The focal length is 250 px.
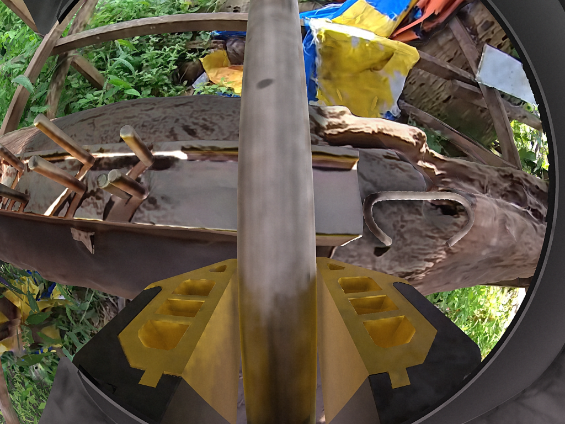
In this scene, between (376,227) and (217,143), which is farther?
(376,227)

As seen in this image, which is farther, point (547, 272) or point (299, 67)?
point (299, 67)

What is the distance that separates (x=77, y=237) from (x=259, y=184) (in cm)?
20.8

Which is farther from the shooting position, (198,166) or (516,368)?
(198,166)

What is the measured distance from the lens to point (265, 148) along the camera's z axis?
77mm

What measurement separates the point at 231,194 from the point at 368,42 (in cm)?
60.3

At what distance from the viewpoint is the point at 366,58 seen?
1.843 ft

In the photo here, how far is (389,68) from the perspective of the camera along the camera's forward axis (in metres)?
0.566

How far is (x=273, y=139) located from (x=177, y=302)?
0.187 feet

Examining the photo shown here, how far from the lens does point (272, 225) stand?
7.3 centimetres

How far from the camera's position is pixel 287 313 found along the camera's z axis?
0.070 meters

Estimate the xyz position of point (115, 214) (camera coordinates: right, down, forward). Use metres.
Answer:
(-0.111, 0.002, 0.140)

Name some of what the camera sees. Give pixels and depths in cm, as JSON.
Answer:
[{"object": "long pegged rack", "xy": [95, 172], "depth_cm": 14.2}, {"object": "white board", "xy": [499, 68], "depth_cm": 42.5}, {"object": "small wood chip", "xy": [89, 236], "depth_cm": 17.4}, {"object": "curved beige-grey hook", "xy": [428, 195], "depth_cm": 21.1}, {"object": "long grey pipe", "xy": [270, 76], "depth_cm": 8.2}]

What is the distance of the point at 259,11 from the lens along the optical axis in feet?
0.297

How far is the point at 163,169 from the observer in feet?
0.490

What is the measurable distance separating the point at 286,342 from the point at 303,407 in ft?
0.091

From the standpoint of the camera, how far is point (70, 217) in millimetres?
138

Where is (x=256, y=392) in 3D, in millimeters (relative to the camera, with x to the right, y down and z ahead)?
(-9, 60, 67)
